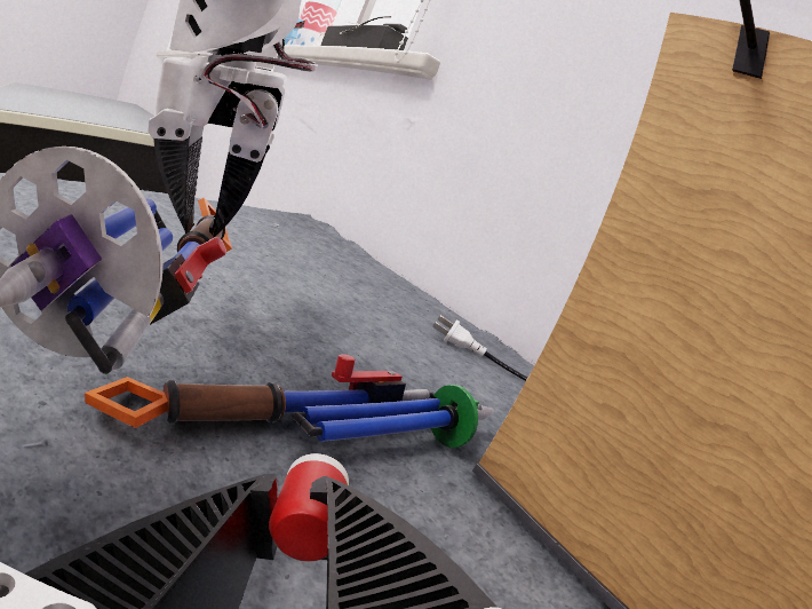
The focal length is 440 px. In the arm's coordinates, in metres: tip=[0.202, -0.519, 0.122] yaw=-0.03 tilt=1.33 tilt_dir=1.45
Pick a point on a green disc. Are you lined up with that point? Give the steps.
Green disc: pixel (468, 405)
Going straight down, the gripper lands: below the picture
Offset right in the picture ≈ 0.072 m
Offset up in the picture ≈ 0.124 m
Picture right, in the arm's axes = (cos(yaw), sin(yaw)) = (cos(-0.03), sin(-0.03)) = (1.000, -0.030)
Picture up, in the arm's axes = (-sin(yaw), cos(yaw)) = (0.030, 1.000)
Move = offset right × picture right + offset up × picture up = 0.072 × (1.000, -0.030) + 0.124 × (0.030, 1.000) = (0.076, 0.122) m
New position = tip + move = (0.202, -0.519) + (0.076, 0.122) = (0.278, -0.397) m
Length of the move = √(0.076² + 0.122²) = 0.144 m
Lined up (within 0.02 m)? 0.144 ≥ 0.02, so no
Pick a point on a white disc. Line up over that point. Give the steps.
White disc: pixel (74, 227)
Going straight down, the gripper lands: below the picture
Offset right in the picture ≈ -0.092 m
Offset up in the picture ≈ 0.029 m
Picture right, in the arm's axes = (cos(yaw), sin(yaw)) = (cos(-0.03), sin(-0.03)) = (1.000, -0.030)
Picture up, in the arm's axes = (-sin(yaw), cos(yaw)) = (0.030, 1.000)
Move = offset right × picture right + offset up × picture up = -0.092 × (1.000, -0.030) + 0.029 × (0.030, 1.000) = (-0.091, 0.032) m
New position = tip + move = (0.202, -0.519) + (-0.091, 0.032) = (0.111, -0.487) m
Length of the move = √((-0.091)² + 0.032²) = 0.096 m
Lined up to begin with (within 0.02 m)? 0.096 ≥ 0.02, so no
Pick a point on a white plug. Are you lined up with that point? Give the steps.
White plug: pixel (456, 332)
Going straight down, the gripper lands: below the picture
Offset right in the picture ≈ 0.105 m
Offset up in the picture ≈ 0.285 m
Picture right, in the arm's axes = (cos(yaw), sin(yaw)) = (cos(-0.03), sin(-0.03)) = (1.000, -0.030)
Picture up, in the arm's axes = (-sin(yaw), cos(yaw)) = (0.030, 1.000)
Move = offset right × picture right + offset up × picture up = 0.105 × (1.000, -0.030) + 0.285 × (0.030, 1.000) = (0.114, 0.282) m
New position = tip + move = (0.202, -0.519) + (0.114, 0.282) = (0.316, -0.237) m
Length of the move = √(0.114² + 0.282²) = 0.304 m
Lined up (within 0.02 m)? 0.304 ≥ 0.02, so no
